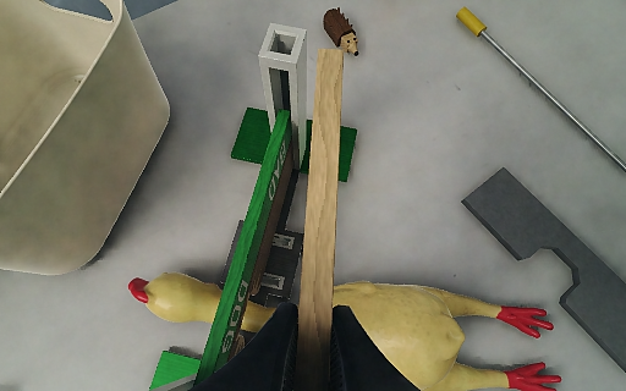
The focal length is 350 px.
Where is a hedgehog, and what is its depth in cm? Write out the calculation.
Position in the image: (330, 21)
Opposite edges: (327, 11), (356, 55)
Size in the image = sqrt((356 - 327)^2 + (55 - 11)^2) = 53 px
Physical size: about 6.7 cm
Distance = focal length * physical size / size in the image = 350 * 6.7 / 53 = 44.2 cm
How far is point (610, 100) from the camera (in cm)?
43.4
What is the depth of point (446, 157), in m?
0.400
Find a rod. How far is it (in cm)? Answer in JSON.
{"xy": [478, 31], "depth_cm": 45.4}
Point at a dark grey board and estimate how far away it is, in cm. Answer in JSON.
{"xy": [523, 218], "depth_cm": 36.4}
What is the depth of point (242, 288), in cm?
25.4
